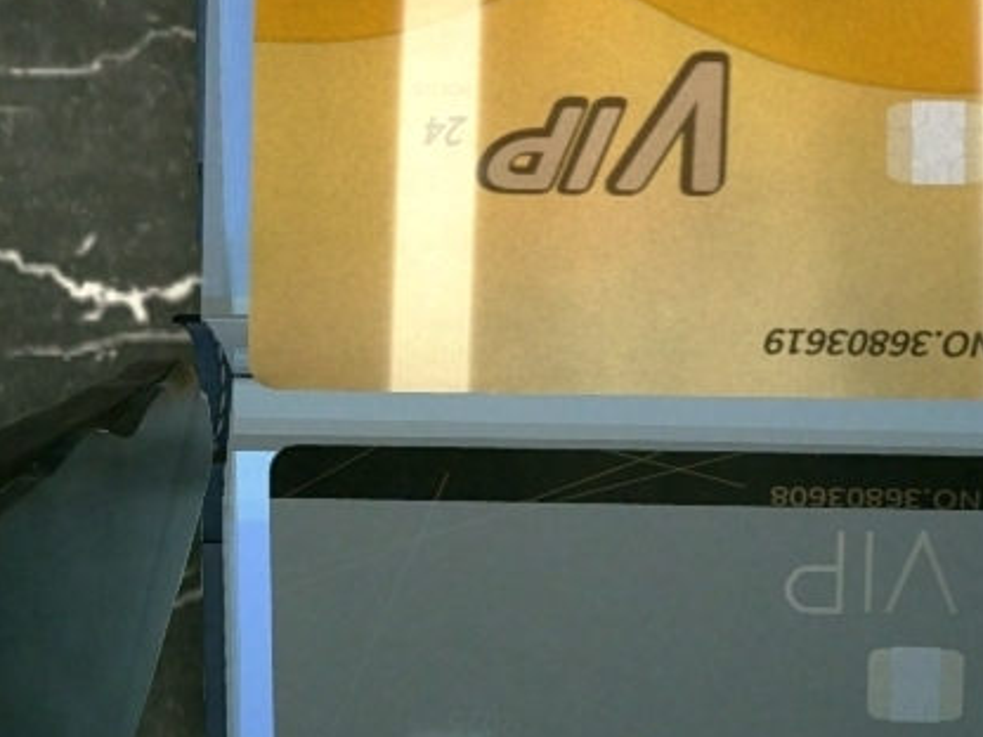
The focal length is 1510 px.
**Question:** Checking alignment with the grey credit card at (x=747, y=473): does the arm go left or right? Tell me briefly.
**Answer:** Right for the grey credit card at (x=747, y=473).

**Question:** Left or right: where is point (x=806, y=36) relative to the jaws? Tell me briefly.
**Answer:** It's right for point (x=806, y=36).

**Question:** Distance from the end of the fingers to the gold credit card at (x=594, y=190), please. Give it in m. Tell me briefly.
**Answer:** 0.025m, roughly.

